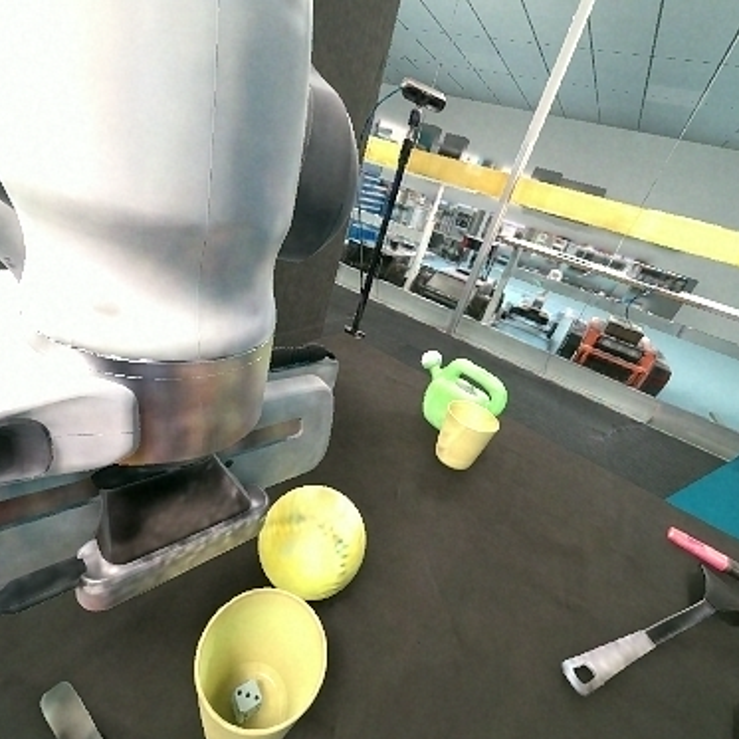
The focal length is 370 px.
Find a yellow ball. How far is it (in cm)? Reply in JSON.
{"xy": [300, 541], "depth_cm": 29.1}
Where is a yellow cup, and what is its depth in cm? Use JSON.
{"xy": [282, 638], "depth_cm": 26.6}
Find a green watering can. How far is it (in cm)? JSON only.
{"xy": [442, 391], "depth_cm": 61.1}
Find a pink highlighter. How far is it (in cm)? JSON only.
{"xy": [718, 557], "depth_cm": 51.5}
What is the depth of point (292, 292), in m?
1.735
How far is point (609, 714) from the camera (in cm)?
31.9
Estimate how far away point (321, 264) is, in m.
1.821
